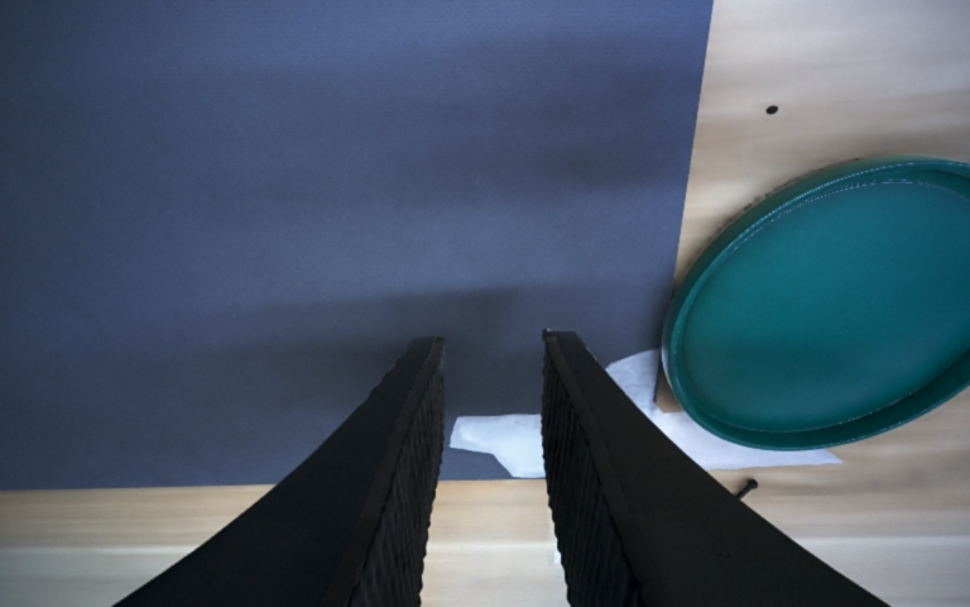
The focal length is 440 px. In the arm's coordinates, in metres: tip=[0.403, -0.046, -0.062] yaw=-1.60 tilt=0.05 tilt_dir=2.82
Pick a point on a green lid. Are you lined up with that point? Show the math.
Green lid: pixel (882, 271)
Where the gripper would land: (496, 288)
Gap right in the image ≈ 0.095 m
Gap up in the image ≈ 0.007 m
Image right, in the arm's axes = (cos(yaw), sin(yaw)) = (cos(-1.60), sin(-1.60)) = (-0.029, -1.000)
Image up, in the arm's axes = (-sin(yaw), cos(yaw)) = (1.000, -0.029)
Move = gap right · image right + gap up · image up = 0.095 · (-0.029, -1.000) + 0.007 · (1.000, -0.029) = (0.004, -0.095) m
Target = tip + move = (0.403, -0.046) + (0.004, -0.095) = (0.407, -0.141) m
Distance to move = √(0.004² + (-0.095)²) = 0.095 m
Lined up (within 0.02 m)? 0.095 ≥ 0.02, so no
